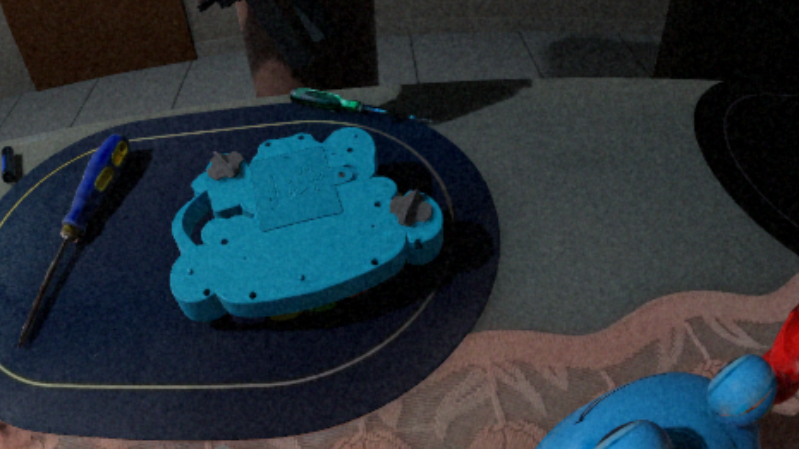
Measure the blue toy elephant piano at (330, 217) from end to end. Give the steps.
Actual size: about 15.7 cm
Edges: (180, 251), (429, 196)
Apparent size = sqrt((429 - 180)^2 + (251 - 196)^2) = 255 px
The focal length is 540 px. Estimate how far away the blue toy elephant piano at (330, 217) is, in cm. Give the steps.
Distance = focal length * actual size / apparent size = 540 * 15.7 / 255 = 33.2 cm
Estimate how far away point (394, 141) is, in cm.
42.6
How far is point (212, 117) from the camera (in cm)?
44.4
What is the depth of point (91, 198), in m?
0.352
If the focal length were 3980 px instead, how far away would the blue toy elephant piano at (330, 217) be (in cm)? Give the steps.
Distance = focal length * actual size / apparent size = 3980 * 15.7 / 255 = 245.0 cm
